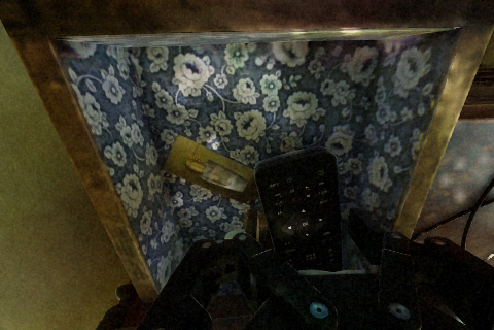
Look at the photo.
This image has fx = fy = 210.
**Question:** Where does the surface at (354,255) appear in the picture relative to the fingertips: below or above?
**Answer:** Below.

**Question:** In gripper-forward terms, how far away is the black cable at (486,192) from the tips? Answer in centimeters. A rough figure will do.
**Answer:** ~6 cm.

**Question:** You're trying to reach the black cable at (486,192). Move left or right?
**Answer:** Right.

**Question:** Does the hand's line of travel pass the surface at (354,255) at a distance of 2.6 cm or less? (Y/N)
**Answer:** N.

